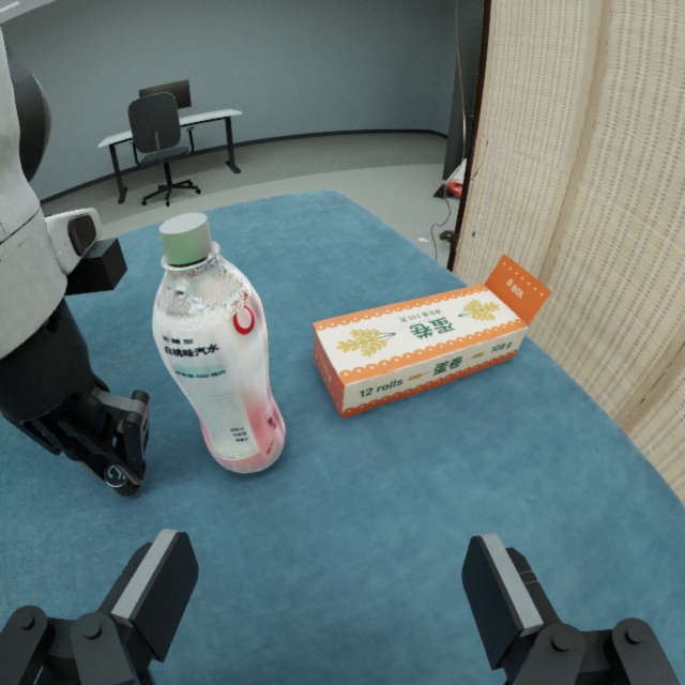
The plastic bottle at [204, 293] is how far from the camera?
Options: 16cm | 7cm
16cm
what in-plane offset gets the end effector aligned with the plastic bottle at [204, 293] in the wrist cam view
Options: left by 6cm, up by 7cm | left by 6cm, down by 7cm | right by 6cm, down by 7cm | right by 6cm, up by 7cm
left by 6cm, up by 7cm
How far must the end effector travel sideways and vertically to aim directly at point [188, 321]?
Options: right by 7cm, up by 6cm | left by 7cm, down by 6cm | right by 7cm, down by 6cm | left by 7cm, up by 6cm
left by 7cm, up by 6cm
